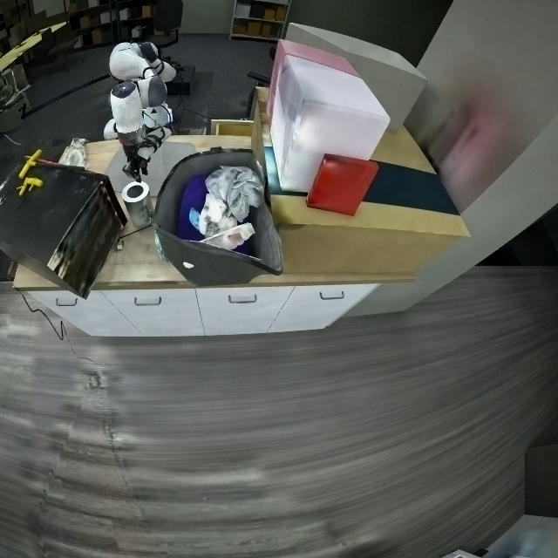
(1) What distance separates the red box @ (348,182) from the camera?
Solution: About 601 mm.
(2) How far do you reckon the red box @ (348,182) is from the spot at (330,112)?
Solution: About 176 mm.
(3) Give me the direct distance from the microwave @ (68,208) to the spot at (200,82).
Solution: About 1681 mm.
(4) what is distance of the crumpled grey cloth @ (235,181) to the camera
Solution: About 764 mm.
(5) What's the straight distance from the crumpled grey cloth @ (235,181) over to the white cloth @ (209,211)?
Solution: About 115 mm.
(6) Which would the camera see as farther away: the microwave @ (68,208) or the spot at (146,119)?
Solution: The spot at (146,119).
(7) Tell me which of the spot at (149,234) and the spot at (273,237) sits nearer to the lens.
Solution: The spot at (273,237).
